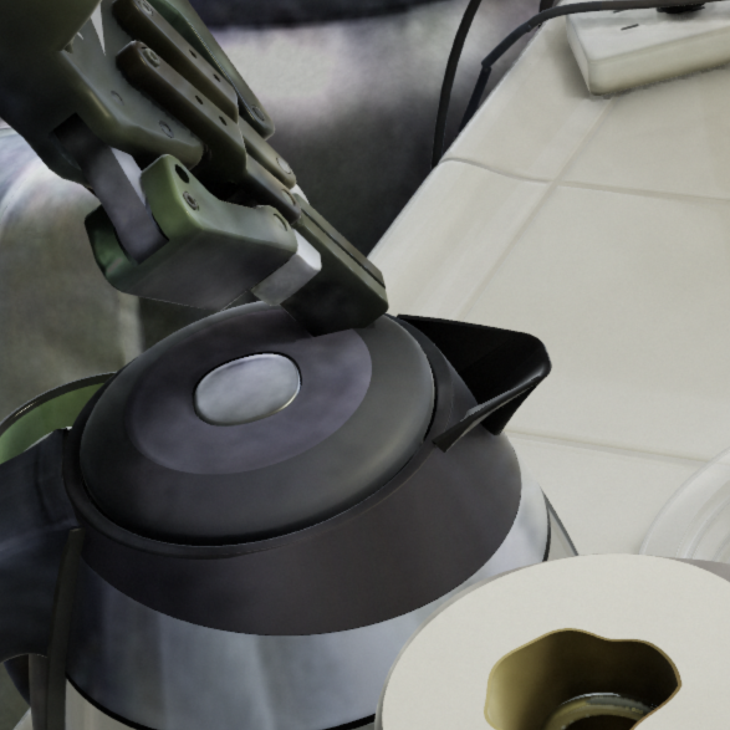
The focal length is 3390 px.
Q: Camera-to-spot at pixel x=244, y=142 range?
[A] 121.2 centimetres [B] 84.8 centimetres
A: [B]
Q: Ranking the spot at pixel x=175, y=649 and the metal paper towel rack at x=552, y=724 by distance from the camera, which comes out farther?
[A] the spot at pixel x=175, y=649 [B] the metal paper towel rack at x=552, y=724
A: [A]
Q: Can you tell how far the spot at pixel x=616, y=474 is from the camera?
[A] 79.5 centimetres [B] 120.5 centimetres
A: [B]
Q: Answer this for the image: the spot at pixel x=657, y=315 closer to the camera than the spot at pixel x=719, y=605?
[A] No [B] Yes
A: [A]
